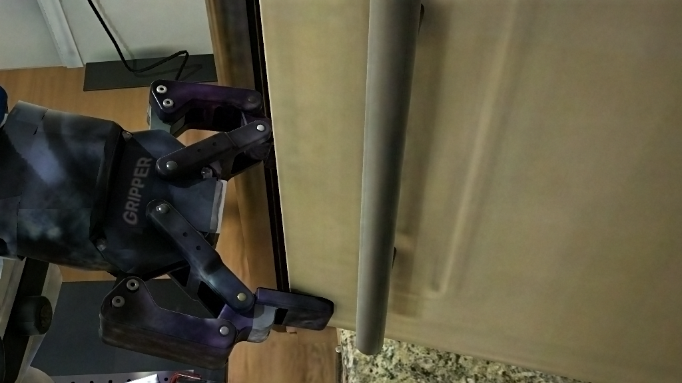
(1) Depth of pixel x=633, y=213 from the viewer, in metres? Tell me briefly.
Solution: The camera is 0.273 m from pixel x=633, y=213.
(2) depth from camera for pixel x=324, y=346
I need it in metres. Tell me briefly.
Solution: 2.022 m.
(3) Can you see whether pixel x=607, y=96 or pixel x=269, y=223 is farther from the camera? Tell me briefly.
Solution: I'd go with pixel x=269, y=223.
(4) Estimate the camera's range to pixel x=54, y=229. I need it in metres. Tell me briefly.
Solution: Looks like 0.354 m.
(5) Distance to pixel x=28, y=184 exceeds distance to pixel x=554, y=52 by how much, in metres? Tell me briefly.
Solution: I'd say 0.125 m.
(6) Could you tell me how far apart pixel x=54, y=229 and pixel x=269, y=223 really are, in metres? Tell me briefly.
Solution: About 1.253 m apart.
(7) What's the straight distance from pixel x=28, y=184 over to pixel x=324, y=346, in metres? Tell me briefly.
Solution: About 1.722 m, straight-line.
